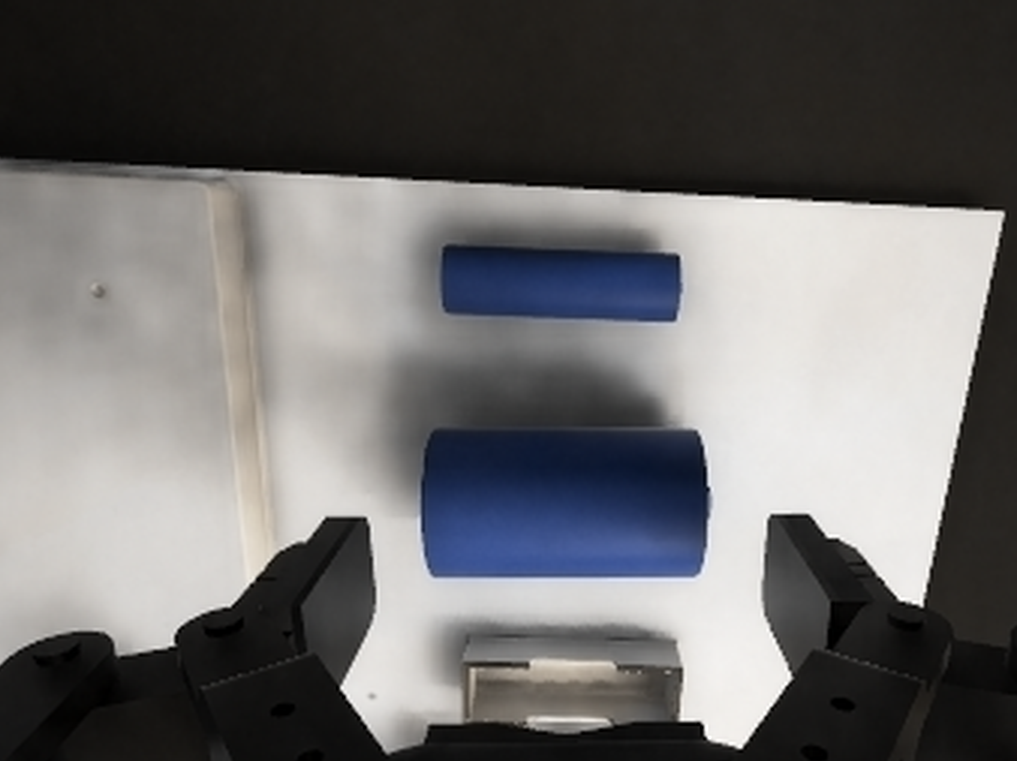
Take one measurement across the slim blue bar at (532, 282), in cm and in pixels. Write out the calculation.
True span: about 5.0 cm
Edges: (439, 279), (682, 288)
Apparent span = sqrt((682 - 439)^2 + (288 - 279)^2) = 243 px
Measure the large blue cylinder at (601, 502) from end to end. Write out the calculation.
True span: about 5.8 cm
Edges: (421, 502), (713, 502)
Apparent span = 713 - 421 = 292 px
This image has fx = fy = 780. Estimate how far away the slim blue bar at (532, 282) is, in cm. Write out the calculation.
Distance from the camera = focal length * true span / apparent span = 780 * 5.0 / 243 = 16.0 cm
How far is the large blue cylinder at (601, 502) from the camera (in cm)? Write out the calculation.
Distance from the camera = focal length * true span / apparent span = 780 * 5.8 / 292 = 15.5 cm
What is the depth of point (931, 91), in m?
0.169
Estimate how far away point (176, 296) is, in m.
0.159
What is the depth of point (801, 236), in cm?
17.2
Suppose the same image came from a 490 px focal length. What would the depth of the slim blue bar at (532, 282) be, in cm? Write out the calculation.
Distance from the camera = focal length * true span / apparent span = 490 * 5.0 / 243 = 10.1 cm
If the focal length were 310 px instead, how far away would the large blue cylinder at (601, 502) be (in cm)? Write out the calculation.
Distance from the camera = focal length * true span / apparent span = 310 * 5.8 / 292 = 6.2 cm
